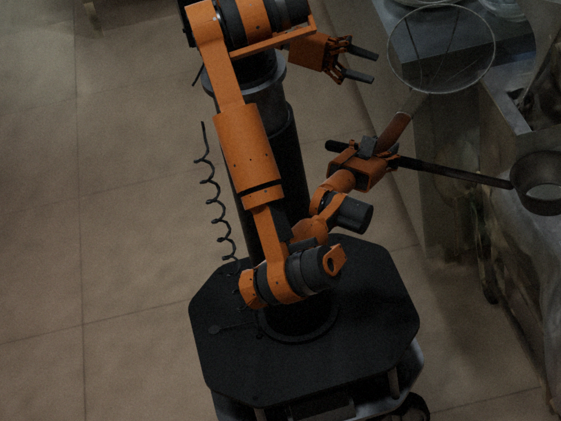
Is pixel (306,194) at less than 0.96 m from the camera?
no
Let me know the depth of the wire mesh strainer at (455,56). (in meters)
2.24
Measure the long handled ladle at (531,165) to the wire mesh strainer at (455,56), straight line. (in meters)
0.29
